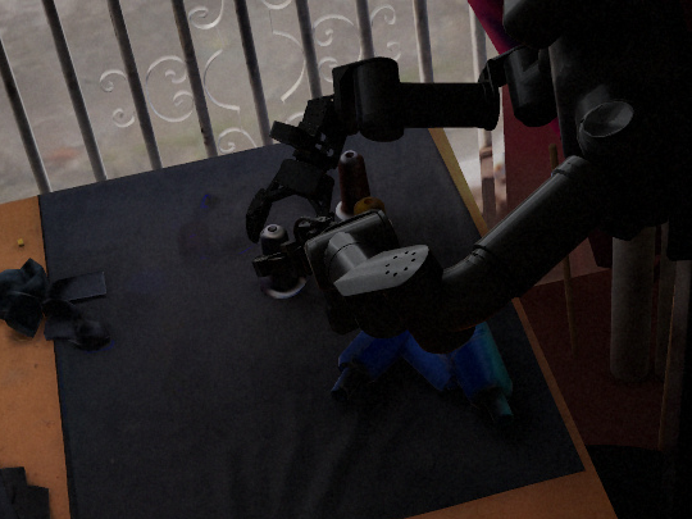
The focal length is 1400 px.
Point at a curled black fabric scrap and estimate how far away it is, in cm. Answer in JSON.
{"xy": [87, 331], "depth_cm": 233.2}
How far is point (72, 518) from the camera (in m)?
2.062
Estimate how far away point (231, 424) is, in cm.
215.5
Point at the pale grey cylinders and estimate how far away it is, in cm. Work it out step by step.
Position in the image: (631, 333)
Opposite edges: (611, 302), (652, 304)
Apparent span = sqrt((652 - 611)**2 + (304 - 302)**2) = 41 px
Physical span ~ 8.9 cm
Depth = focal length * physical span / apparent span = 1400 * 8.9 / 41 = 303.9 cm
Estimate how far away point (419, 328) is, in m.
1.688
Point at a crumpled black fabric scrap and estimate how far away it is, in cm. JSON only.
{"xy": [18, 309], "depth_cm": 238.9}
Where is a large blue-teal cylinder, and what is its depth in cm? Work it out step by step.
Position in the image: (485, 377)
Opposite edges: (462, 389), (506, 368)
Apparent span = sqrt((506 - 462)**2 + (389 - 368)**2) = 49 px
Physical span ~ 7.2 cm
Depth = focal length * physical span / apparent span = 1400 * 7.2 / 49 = 205.7 cm
